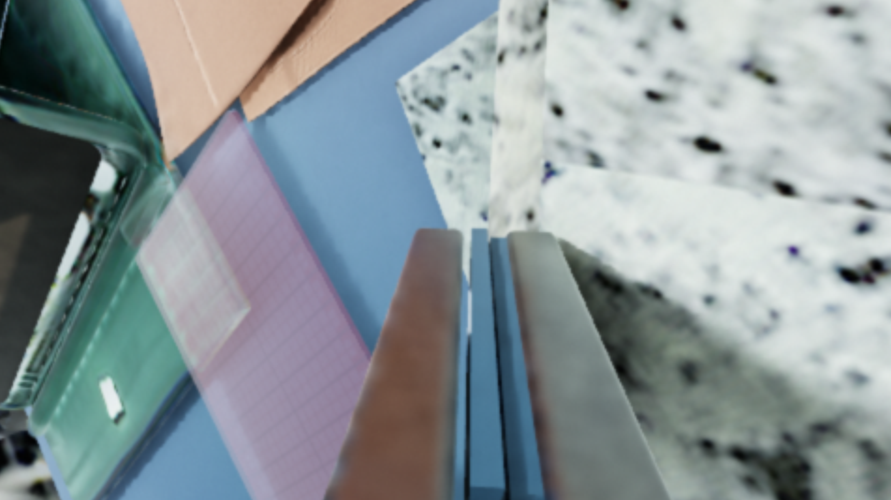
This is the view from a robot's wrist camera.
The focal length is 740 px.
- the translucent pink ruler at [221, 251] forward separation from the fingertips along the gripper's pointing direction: 14.5 cm.
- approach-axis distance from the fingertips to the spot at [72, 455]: 25.3 cm.
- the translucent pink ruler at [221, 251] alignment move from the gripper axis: Left 8.5 cm and down 4.3 cm.
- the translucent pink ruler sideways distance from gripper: Left 8.5 cm.
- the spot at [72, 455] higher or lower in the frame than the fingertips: Lower.
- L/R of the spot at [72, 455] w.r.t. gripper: Left.
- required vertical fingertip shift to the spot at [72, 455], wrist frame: Down 19.8 cm.
